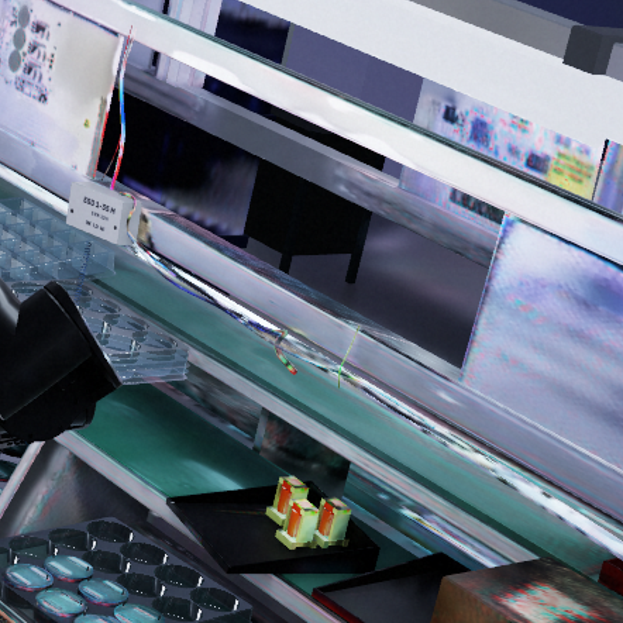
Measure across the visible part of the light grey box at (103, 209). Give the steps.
Actual size: about 5.6 cm
Opposite edges: (94, 235), (111, 190)
Size in pixels = sqrt((111 - 94)^2 + (235 - 190)^2) = 48 px
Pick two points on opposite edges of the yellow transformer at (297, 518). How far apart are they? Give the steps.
Actual size: about 5.5 cm
Opposite edges: (295, 548), (299, 499)
Size in pixels = sqrt((299 - 295)^2 + (548 - 499)^2) = 49 px
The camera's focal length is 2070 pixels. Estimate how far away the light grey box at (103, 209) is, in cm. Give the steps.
Distance = focal length * actual size / size in pixels = 2070 * 5.6 / 48 = 241.5 cm
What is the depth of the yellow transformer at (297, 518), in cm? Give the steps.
Distance = focal length * actual size / size in pixels = 2070 * 5.5 / 49 = 232.3 cm
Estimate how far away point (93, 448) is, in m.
2.496
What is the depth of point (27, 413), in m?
1.936
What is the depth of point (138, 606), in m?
2.447
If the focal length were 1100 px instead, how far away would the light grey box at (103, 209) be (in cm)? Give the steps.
Distance = focal length * actual size / size in pixels = 1100 * 5.6 / 48 = 128.3 cm
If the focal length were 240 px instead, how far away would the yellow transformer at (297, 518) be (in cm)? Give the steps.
Distance = focal length * actual size / size in pixels = 240 * 5.5 / 49 = 26.9 cm
